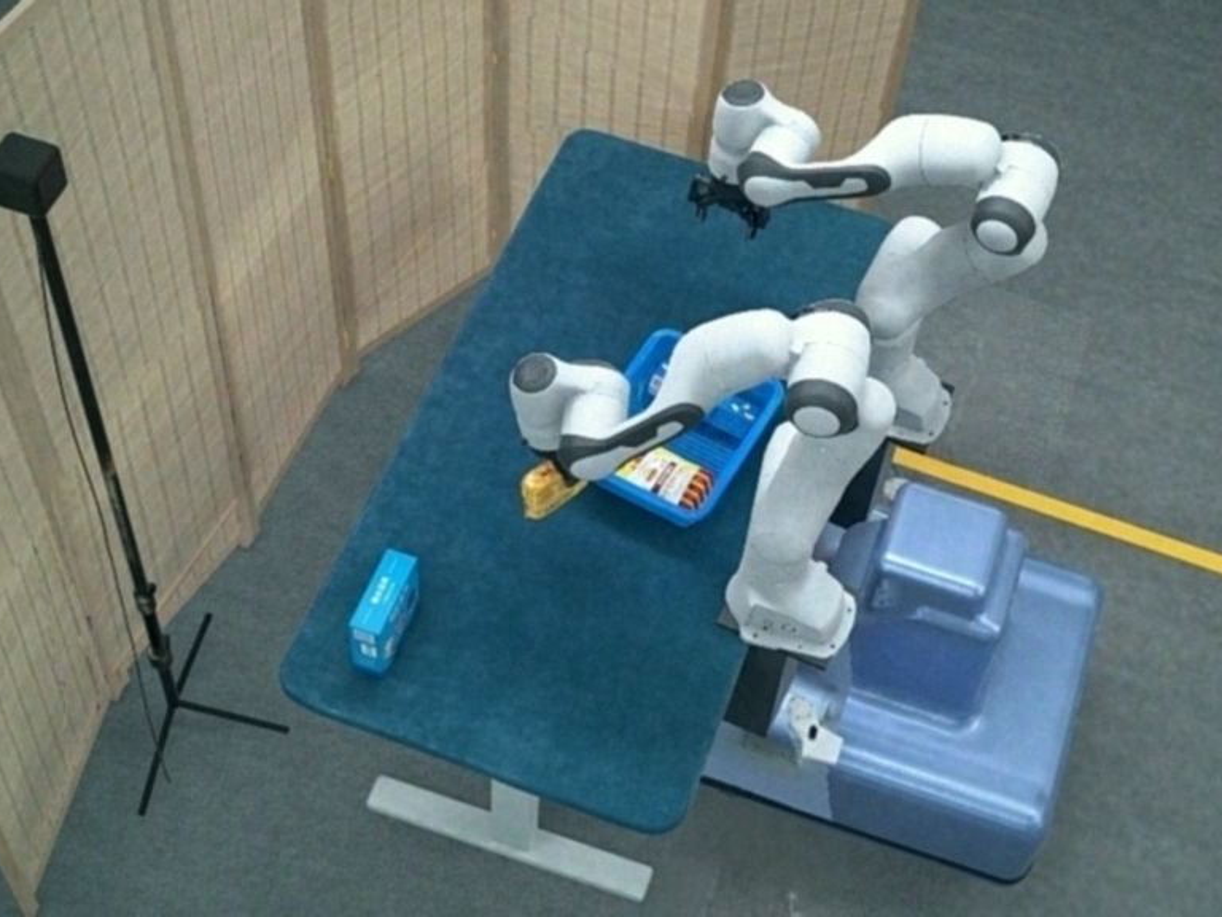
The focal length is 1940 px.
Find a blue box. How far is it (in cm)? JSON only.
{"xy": [398, 596], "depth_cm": 311.3}
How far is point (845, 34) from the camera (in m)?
3.854
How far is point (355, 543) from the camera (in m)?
3.324
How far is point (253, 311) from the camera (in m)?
3.733
